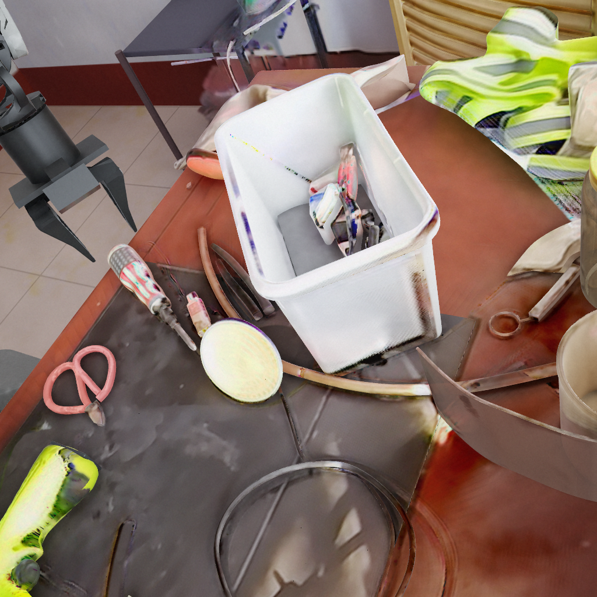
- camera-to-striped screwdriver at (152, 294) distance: 66.2 cm
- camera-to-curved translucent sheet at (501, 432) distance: 40.4 cm
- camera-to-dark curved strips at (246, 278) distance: 64.9 cm
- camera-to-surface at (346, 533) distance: 45.8 cm
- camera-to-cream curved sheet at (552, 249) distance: 54.7 cm
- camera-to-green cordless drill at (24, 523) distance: 51.1 cm
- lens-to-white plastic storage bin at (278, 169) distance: 63.8 cm
